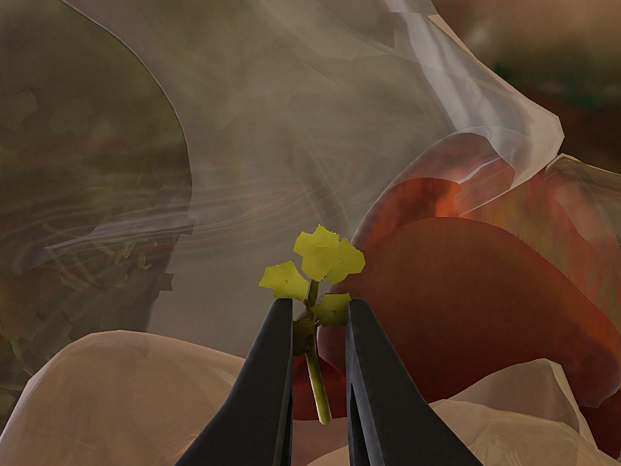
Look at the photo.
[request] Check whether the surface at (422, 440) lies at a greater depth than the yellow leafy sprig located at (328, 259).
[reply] No
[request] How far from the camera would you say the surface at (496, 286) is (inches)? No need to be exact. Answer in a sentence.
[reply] The camera sees the surface at (496, 286) at a depth of 8 in.
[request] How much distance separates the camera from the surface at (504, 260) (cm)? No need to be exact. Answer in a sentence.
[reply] The depth of the surface at (504, 260) is 20 cm.
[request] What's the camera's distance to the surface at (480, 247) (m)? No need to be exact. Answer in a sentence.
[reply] In this image, the depth of the surface at (480, 247) is roughly 0.20 m.
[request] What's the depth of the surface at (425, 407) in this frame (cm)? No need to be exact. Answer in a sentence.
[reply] The z-distance from the camera to the surface at (425, 407) is 9 cm.
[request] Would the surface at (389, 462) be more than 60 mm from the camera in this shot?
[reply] Yes
